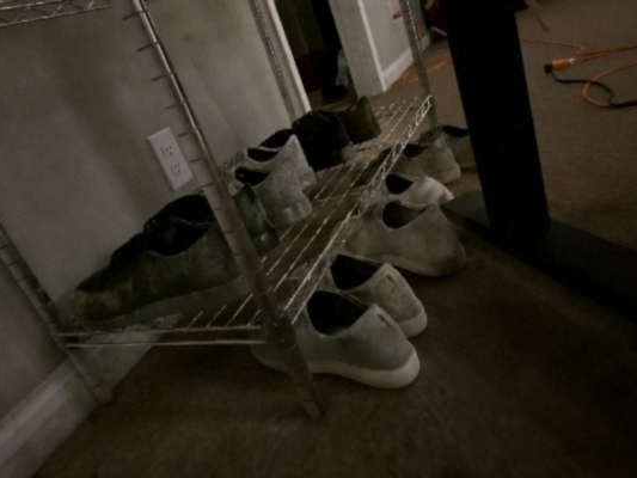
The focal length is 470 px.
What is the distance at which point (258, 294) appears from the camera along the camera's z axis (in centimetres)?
48.7

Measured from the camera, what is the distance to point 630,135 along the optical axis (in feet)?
3.145

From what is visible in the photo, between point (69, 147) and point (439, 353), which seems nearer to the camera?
point (439, 353)

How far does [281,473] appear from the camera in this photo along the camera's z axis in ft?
1.664

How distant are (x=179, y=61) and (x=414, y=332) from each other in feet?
2.612

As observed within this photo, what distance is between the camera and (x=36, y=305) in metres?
0.660

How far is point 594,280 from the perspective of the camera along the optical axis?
21.07 inches

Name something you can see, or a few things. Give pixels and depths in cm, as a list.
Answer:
- dark trainer [194, 277]: 56.2 cm
- wire shoe rack [293, 357]: 52.2 cm

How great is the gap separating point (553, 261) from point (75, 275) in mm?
701

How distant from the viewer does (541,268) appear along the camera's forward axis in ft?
2.011

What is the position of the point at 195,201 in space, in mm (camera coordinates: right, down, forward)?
(-191, -58, 723)

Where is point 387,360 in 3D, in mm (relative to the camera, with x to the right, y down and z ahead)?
(80, 140, 548)

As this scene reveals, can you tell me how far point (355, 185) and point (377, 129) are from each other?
0.211 m

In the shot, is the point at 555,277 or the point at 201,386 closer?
the point at 555,277

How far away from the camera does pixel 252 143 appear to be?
1.258 meters

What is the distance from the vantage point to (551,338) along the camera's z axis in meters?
0.551

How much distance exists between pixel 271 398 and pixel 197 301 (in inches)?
6.51

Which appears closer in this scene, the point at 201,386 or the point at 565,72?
the point at 201,386
